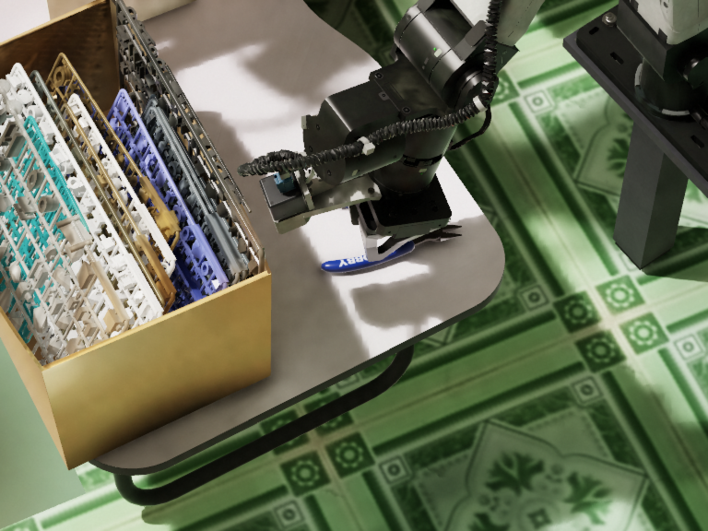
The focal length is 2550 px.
distance from camera to the bronze runner seen at (144,247) (feet) = 7
distance camera to the brown cardboard box seen at (200,357) (feet) = 7
the olive runner seen at (80,156) depth estimate (feet) = 7
the dark grey runner seen at (143,79) depth (feet) = 7
distance camera to the spot at (137,298) (feet) = 7
